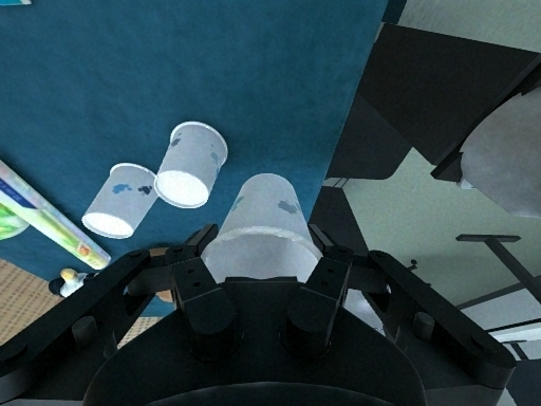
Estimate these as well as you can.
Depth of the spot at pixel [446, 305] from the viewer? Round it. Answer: 7 centimeters
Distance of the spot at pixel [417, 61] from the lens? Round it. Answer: 34 centimeters
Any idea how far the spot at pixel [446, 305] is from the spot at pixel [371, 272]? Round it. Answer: 3 centimeters
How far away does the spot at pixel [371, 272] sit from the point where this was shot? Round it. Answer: 10 centimeters
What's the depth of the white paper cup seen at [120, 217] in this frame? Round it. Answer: 23 centimeters
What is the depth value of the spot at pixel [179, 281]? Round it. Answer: 7 centimeters
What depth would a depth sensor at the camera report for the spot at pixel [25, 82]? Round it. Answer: 20 centimeters
